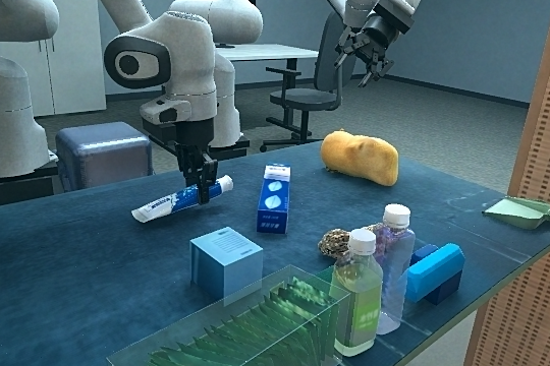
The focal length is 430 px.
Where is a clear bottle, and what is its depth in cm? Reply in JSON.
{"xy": [367, 272], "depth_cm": 49.6}
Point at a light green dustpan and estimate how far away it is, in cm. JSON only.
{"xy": [540, 211], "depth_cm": 95.6}
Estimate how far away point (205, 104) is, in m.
0.746
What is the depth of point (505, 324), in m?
1.220
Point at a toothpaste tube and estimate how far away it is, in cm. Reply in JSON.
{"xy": [175, 201], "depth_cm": 79.8}
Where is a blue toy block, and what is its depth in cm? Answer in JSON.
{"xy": [432, 283], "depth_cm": 59.7}
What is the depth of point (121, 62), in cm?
69.1
